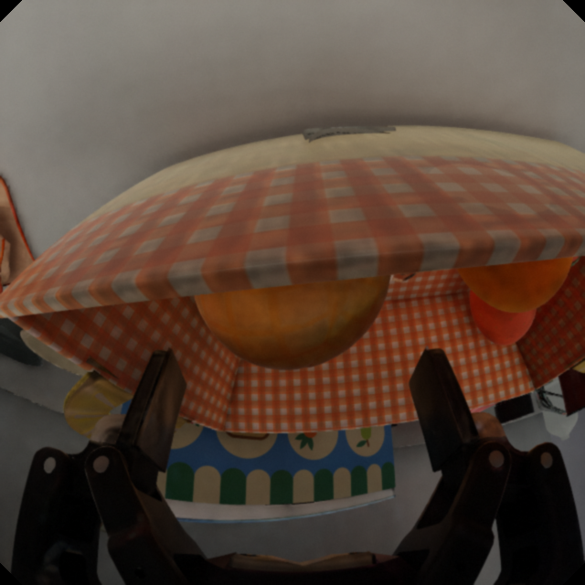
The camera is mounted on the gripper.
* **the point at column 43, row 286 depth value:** 0.041 m
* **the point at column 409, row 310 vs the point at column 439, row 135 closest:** the point at column 439, row 135
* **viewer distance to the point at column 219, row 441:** 0.196 m
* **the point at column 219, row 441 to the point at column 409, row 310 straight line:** 0.186 m
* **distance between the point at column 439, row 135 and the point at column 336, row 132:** 0.039 m
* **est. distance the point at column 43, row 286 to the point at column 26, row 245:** 0.206 m
